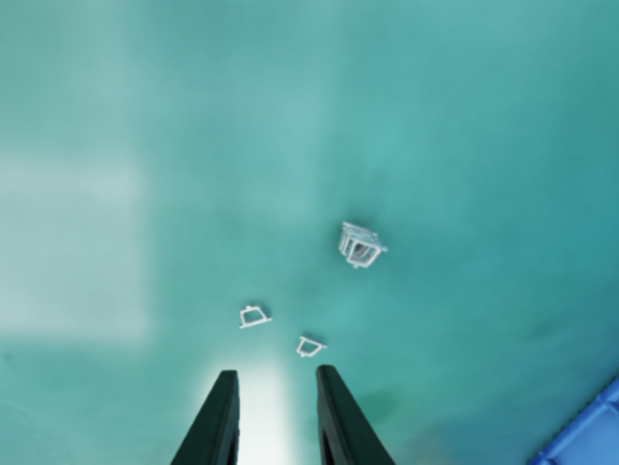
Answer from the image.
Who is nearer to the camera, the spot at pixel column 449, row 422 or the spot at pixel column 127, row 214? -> the spot at pixel column 127, row 214
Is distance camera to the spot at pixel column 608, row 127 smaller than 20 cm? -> yep
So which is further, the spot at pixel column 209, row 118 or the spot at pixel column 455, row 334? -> the spot at pixel column 455, row 334
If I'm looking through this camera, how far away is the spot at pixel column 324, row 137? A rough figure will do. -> approx. 9 cm
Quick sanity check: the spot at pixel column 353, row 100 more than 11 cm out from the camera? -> nope
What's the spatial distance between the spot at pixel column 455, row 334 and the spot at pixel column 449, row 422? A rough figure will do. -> approx. 7 cm
